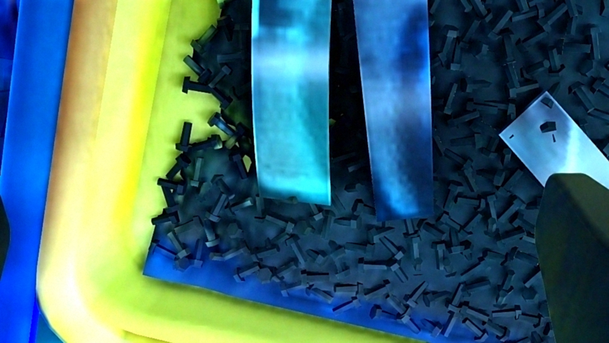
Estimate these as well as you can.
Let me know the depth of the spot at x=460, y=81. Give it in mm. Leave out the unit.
160

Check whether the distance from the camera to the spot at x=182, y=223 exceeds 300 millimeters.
nope

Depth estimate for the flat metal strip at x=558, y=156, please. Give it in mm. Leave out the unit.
160

